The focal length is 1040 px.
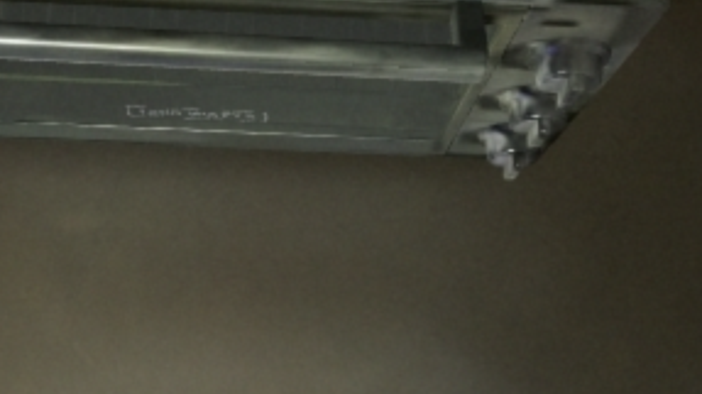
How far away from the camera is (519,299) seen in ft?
2.54

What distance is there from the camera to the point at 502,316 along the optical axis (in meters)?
0.77

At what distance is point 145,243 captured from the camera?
2.482 feet

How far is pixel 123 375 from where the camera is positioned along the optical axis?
0.73 metres

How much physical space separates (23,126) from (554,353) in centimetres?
41.2

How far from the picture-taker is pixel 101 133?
2.389 feet

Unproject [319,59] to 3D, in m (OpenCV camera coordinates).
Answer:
(-0.016, -0.066, 0.513)

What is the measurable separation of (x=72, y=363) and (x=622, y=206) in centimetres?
42.5

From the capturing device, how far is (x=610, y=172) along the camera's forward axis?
2.657 feet

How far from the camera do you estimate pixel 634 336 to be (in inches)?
30.49

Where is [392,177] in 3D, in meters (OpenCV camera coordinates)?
(0.031, -0.014, 0.791)

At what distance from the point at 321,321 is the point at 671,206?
283 millimetres

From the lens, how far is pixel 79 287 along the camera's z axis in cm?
74.2

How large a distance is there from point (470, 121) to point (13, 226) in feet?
1.10

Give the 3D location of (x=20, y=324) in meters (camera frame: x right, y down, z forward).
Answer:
(-0.235, 0.090, 0.730)

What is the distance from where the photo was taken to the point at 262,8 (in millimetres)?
548
